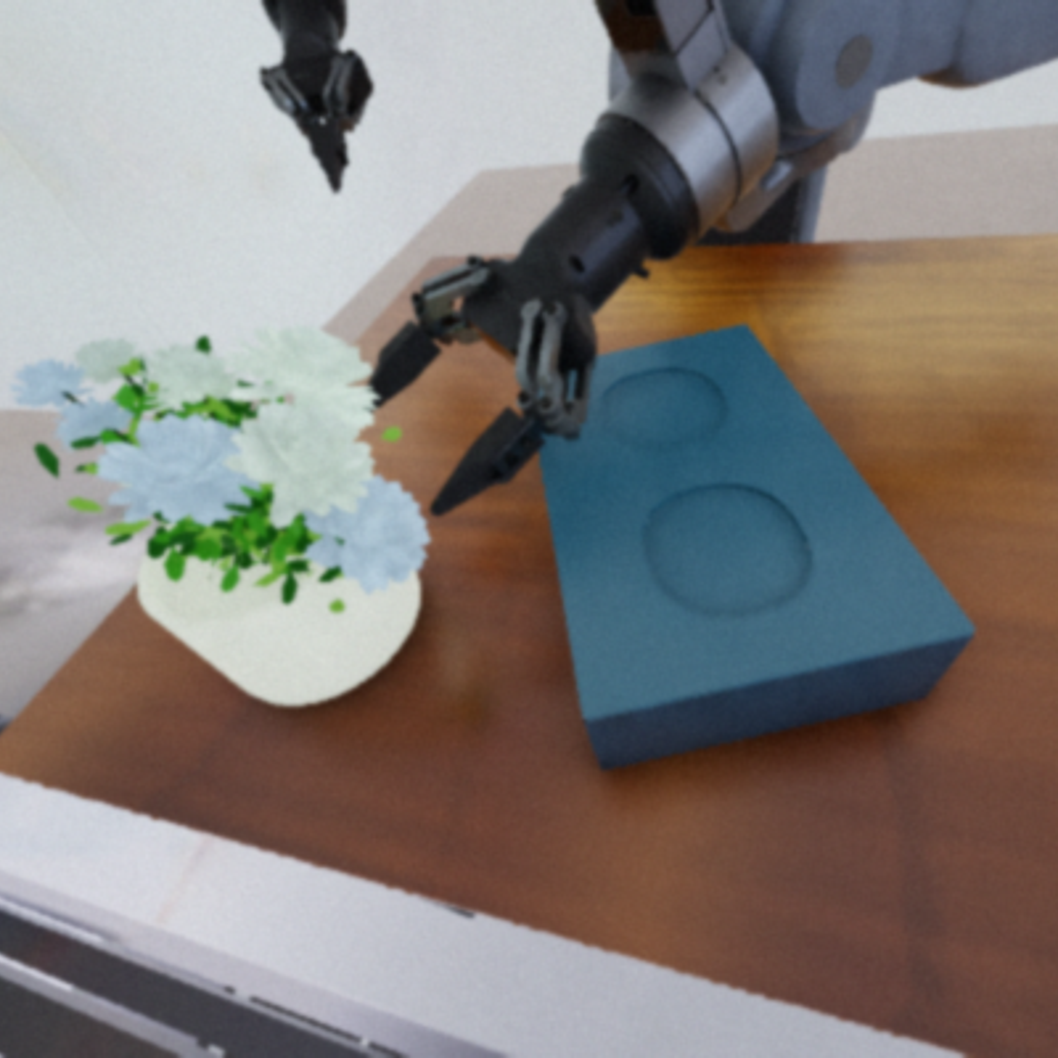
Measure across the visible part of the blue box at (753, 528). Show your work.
Actual span: about 14.8 cm
Opposite edges: (558, 572), (880, 500)
Span in the image = sqrt((880 - 558)^2 + (572 - 500)^2) = 330 px
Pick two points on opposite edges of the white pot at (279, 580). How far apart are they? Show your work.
Actual span: about 17.1 cm
Opposite edges: (169, 346), (374, 673)
Span in the image = sqrt((374 - 169)^2 + (673 - 346)^2) = 386 px
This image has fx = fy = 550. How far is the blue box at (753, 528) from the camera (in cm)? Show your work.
Distance from the camera = focal length * actual span / span in the image = 550 * 14.8 / 330 = 24.7 cm
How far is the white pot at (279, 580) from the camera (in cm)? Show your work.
Distance from the camera = focal length * actual span / span in the image = 550 * 17.1 / 386 = 24.4 cm
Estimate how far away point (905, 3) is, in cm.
24.3
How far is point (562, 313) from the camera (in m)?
0.240
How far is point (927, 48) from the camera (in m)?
0.262
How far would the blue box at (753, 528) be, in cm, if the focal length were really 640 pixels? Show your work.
Distance from the camera = focal length * actual span / span in the image = 640 * 14.8 / 330 = 28.7 cm
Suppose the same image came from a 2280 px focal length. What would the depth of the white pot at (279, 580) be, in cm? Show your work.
Distance from the camera = focal length * actual span / span in the image = 2280 * 17.1 / 386 = 101.0 cm
